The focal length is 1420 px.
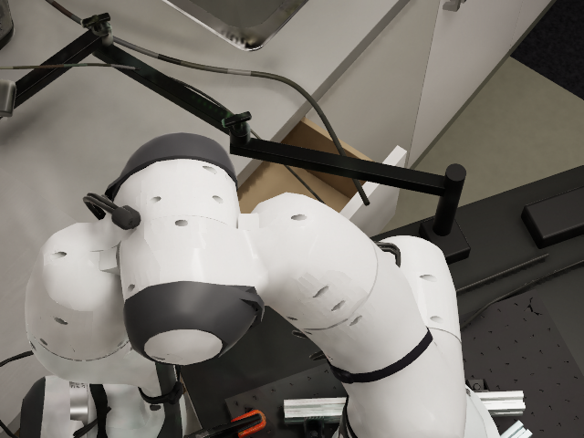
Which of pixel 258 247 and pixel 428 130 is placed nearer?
pixel 258 247

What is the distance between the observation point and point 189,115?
83.92 inches

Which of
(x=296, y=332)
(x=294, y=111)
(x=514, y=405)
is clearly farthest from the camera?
(x=294, y=111)

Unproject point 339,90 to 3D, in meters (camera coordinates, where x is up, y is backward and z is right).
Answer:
(0.214, -2.366, 0.080)

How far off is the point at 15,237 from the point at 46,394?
0.51 m

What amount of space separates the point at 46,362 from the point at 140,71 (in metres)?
0.65

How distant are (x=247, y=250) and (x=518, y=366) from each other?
0.74 meters

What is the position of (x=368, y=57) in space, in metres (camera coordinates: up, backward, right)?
(0.273, -2.393, 0.128)

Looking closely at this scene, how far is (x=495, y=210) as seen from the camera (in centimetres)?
202.7

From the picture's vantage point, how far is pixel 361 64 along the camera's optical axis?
2.38 m

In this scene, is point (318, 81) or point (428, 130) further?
point (428, 130)

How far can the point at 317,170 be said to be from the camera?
190.2 centimetres

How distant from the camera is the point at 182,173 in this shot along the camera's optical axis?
126.1 centimetres

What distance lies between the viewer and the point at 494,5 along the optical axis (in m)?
2.90

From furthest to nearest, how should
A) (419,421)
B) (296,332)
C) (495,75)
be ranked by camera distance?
(495,75), (296,332), (419,421)

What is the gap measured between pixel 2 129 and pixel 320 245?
98.1 centimetres

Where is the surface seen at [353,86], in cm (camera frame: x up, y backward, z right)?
(22.6, -241.5, 10.5)

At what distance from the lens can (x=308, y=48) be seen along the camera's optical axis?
2203mm

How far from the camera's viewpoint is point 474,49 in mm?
2974

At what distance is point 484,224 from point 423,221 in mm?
86

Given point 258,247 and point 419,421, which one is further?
point 419,421

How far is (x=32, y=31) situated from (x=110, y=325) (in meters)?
1.00

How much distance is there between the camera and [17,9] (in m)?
2.22
